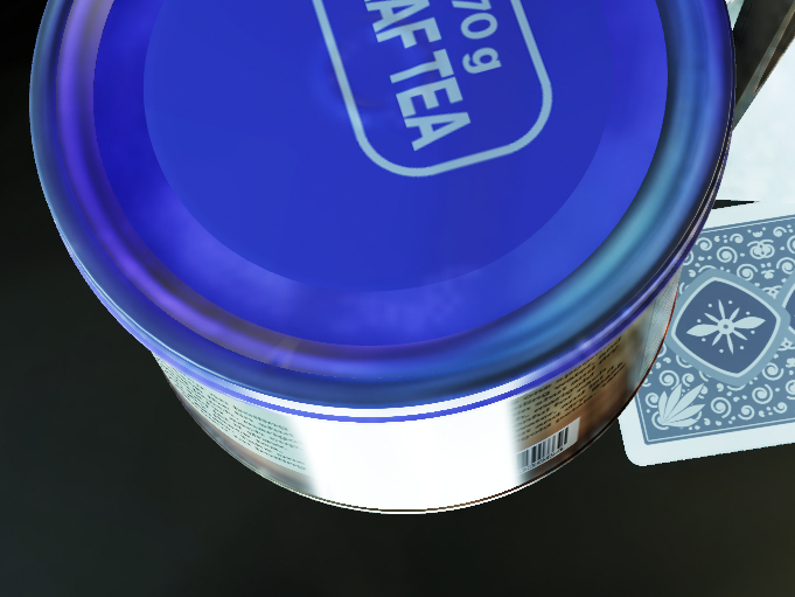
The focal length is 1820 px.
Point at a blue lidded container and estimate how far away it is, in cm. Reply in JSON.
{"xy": [249, 46], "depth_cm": 23.0}
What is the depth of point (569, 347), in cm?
20.9
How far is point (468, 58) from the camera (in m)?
0.225
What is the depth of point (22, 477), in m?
0.453
